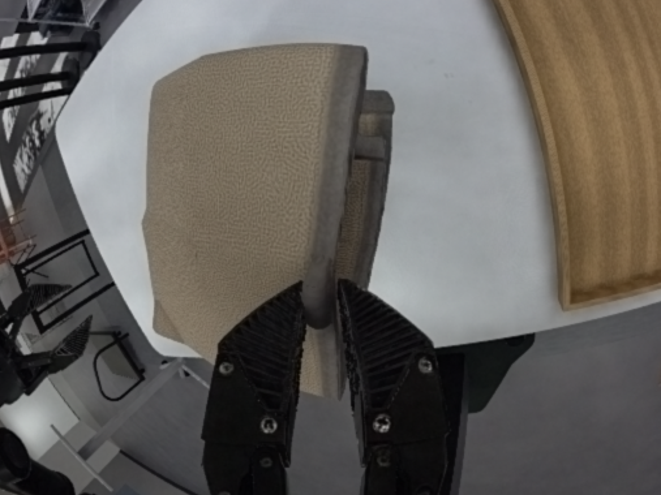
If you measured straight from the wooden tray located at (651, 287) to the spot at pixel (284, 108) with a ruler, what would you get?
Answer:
38.6 centimeters
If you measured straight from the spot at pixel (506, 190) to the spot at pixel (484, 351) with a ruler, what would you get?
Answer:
76.7 centimeters
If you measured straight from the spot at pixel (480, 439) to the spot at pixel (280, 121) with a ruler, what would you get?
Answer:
192.3 centimeters
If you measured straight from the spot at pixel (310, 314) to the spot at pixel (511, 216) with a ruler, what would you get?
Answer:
25.2 centimeters
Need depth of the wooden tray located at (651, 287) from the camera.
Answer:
21.9 centimeters
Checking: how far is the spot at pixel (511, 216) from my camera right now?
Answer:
28.2 centimeters
